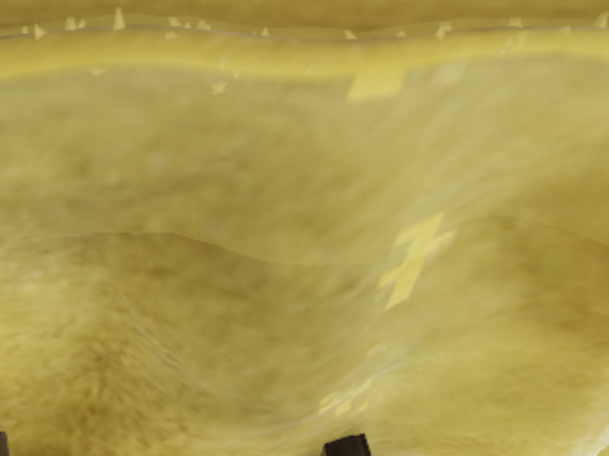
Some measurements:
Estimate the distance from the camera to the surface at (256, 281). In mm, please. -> 76 millimetres
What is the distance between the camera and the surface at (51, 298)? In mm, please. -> 90 millimetres
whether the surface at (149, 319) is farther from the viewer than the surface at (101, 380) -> No
